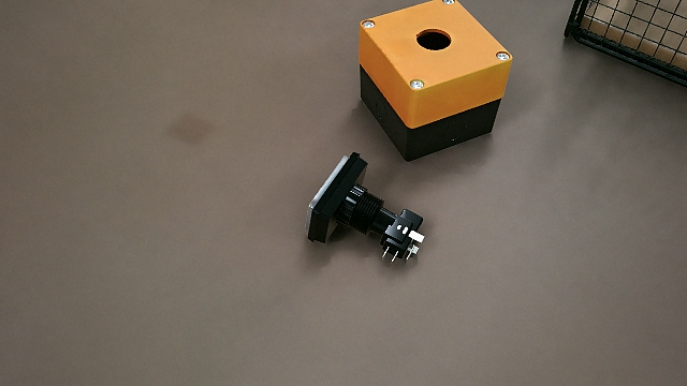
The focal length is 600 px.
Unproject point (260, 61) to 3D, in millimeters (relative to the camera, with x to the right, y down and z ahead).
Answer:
(-65, -103, 471)

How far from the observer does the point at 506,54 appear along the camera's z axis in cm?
37.4

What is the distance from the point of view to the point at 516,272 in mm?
349

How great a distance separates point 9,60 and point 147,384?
0.309 m

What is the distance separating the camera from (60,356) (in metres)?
0.320

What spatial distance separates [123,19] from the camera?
0.507 meters

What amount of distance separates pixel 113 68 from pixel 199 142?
112mm

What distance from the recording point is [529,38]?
0.486 m

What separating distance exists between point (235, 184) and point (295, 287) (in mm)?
88

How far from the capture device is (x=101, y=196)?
38.8cm

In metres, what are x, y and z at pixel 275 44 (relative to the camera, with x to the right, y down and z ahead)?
(-0.055, -0.120, 0.484)

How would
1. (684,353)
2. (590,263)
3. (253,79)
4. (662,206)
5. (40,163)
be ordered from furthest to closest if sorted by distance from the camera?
(253,79) > (40,163) > (662,206) > (590,263) > (684,353)

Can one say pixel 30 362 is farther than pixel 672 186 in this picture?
No

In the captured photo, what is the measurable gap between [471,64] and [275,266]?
0.556 ft

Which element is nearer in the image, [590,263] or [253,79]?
[590,263]

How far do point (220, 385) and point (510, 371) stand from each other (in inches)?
5.91

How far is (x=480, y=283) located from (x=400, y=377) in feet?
0.242

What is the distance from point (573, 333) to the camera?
0.325 m

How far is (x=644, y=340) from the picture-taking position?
322 millimetres

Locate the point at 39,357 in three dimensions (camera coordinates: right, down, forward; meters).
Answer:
(-0.162, 0.088, 0.320)

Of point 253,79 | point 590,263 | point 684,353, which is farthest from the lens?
point 253,79

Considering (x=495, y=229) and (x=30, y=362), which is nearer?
(x=30, y=362)

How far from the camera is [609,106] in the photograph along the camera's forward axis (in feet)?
1.427
